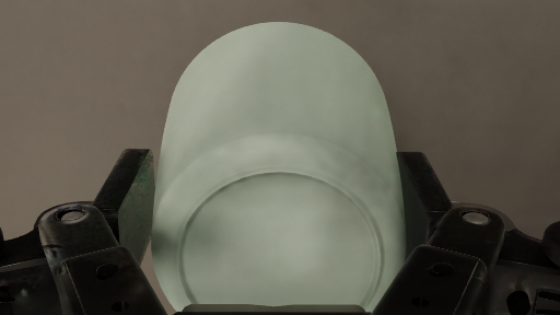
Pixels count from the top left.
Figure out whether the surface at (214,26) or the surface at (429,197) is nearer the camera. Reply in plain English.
Pretty sure it's the surface at (429,197).

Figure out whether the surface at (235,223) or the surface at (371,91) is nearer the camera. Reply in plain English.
Pretty sure it's the surface at (235,223).

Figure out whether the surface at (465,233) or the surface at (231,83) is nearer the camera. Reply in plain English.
Pretty sure it's the surface at (465,233).

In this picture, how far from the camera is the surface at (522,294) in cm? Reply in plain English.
Maybe 11.9 centimetres.

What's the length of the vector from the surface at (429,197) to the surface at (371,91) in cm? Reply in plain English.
About 4.8 centimetres.

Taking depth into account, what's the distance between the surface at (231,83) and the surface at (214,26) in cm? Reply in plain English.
Estimated: 15.2 centimetres.

